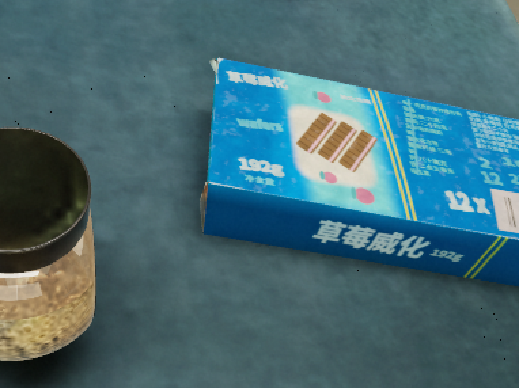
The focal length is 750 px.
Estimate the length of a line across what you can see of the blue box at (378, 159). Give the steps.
Real size ≈ 10.4 cm
Edges: (362, 260), (390, 93)
Size in the image = sqrt((390 - 362)^2 + (260 - 93)^2) = 169 px
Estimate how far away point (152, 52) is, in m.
0.507
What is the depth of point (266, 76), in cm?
44.7
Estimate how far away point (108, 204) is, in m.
0.428
